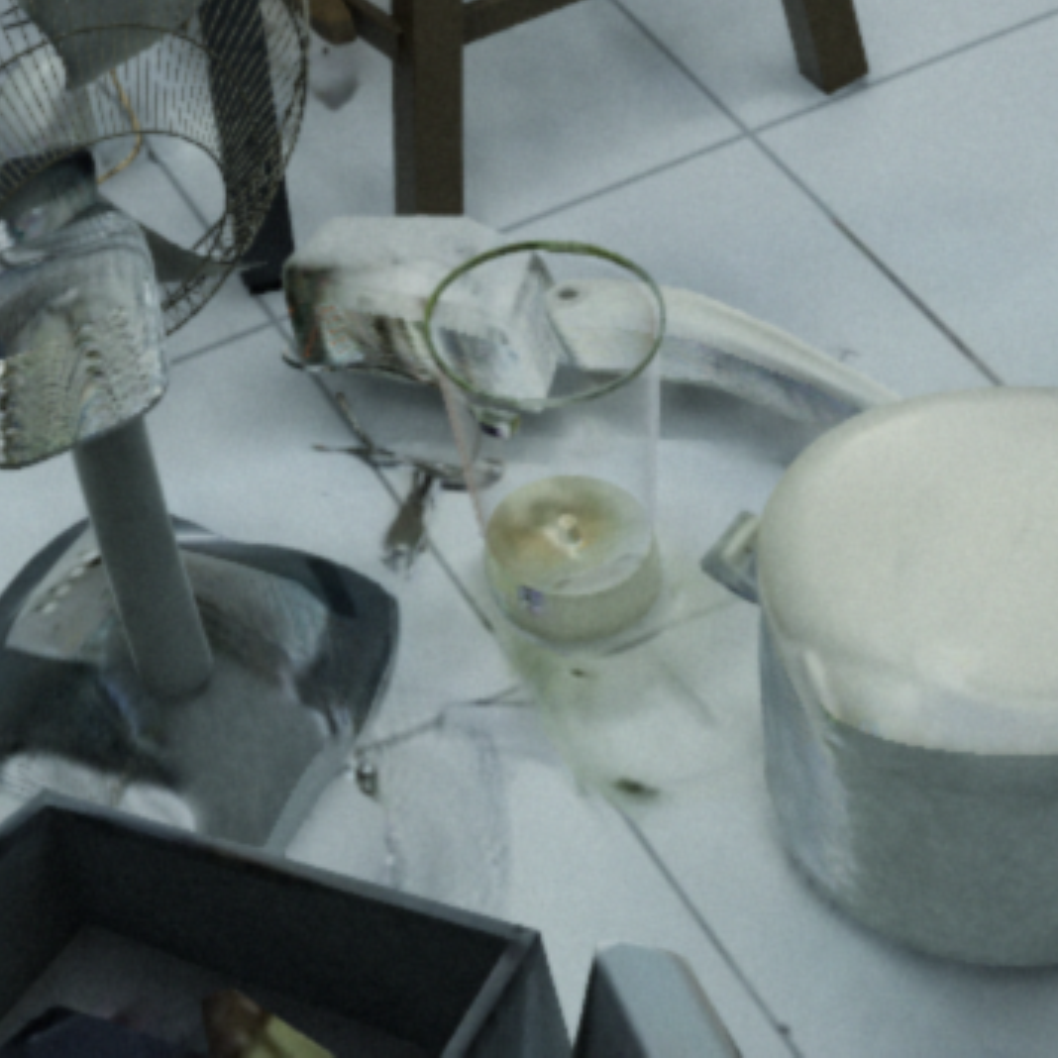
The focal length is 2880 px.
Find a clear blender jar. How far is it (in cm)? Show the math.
Pixel: (533, 447)
Endpoints: (545, 241), (545, 638)
Span in pixels = 638 − 241 = 397 px
True span ≈ 26.2 cm
Depth = focal length × true span ÷ span in pixels = 2880 × 26.2 ÷ 397 = 190.1 cm
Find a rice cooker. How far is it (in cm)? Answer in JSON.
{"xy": [1032, 539], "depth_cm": 156.5}
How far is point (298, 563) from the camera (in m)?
1.917
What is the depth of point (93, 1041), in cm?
142.6
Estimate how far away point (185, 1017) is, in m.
1.464
